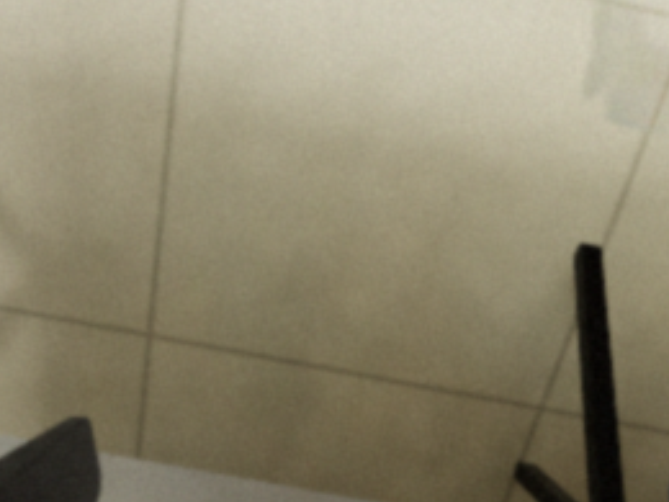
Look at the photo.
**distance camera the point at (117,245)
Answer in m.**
1.019

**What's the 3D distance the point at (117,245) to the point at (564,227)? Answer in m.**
0.619

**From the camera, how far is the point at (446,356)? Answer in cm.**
107.8

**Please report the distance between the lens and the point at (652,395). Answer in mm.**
1090

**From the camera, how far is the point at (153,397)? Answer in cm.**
114.8

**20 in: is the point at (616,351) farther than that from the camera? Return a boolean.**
true

